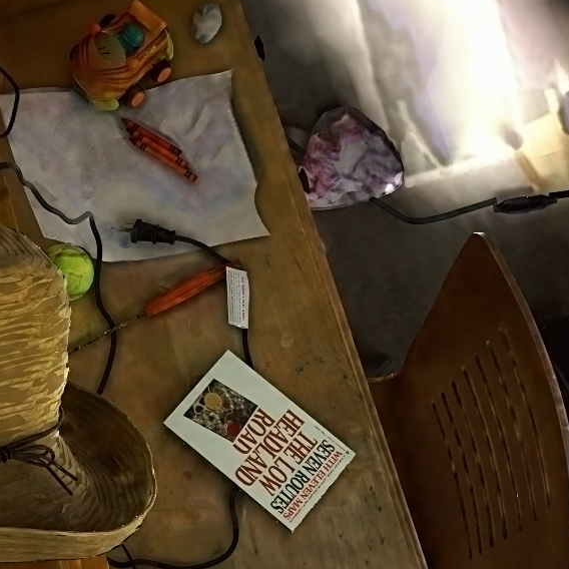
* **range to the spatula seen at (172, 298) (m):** 1.60
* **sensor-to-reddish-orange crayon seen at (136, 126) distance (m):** 1.67
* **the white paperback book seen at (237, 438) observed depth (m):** 1.55
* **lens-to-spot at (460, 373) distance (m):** 1.74
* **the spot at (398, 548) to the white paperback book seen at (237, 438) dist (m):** 0.20
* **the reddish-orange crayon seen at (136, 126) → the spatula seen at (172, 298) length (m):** 0.21
